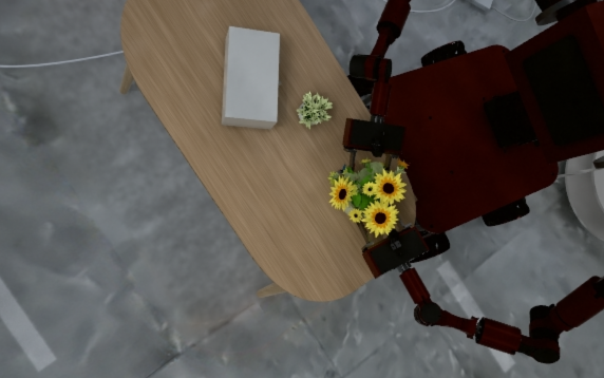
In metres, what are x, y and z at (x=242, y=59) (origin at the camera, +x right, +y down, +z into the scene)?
(-0.156, -0.338, 1.372)

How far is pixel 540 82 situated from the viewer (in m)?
1.255

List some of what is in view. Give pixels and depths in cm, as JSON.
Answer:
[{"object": "potted sunflower plant", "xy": [372, 202], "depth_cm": 138.6}, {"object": "desktop storage box", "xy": [253, 64], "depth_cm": 137.8}, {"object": "small green plant", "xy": [309, 117], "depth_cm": 143.8}]

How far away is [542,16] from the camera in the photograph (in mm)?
1192

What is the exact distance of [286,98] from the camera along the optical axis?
147.6 cm

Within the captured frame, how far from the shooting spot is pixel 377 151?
1.368 metres

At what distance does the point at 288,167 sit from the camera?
1451 mm

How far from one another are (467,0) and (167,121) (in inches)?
59.39

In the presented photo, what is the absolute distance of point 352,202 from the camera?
1.404 metres

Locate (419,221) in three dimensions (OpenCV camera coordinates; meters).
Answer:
(0.378, 0.103, 1.682)

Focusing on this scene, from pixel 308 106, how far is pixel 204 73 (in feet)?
0.974

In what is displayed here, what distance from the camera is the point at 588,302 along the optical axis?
4.089 feet

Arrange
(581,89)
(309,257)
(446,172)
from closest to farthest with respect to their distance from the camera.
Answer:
(581,89) < (309,257) < (446,172)

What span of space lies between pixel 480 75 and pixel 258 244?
101.3 centimetres

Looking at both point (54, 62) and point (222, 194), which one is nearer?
point (222, 194)

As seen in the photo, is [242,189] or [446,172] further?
[446,172]

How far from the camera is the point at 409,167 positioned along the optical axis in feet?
5.573

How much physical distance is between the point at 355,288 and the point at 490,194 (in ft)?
2.081
